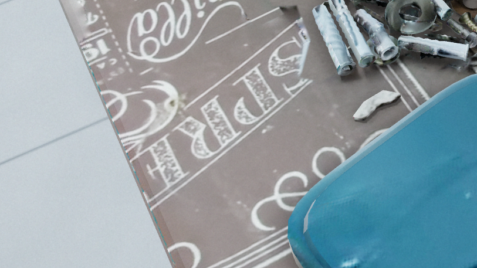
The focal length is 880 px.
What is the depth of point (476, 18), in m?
0.49
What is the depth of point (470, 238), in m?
0.39
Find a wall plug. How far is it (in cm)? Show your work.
Pixel: (445, 51)
Opposite edges: (397, 42), (468, 52)
Apparent size = sqrt((468 - 397)^2 + (52 - 42)^2) = 72 px
Actual size ≈ 3.7 cm
Depth = focal length * actual size / apparent size = 880 * 3.7 / 72 = 45.2 cm
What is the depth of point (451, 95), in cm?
44.0
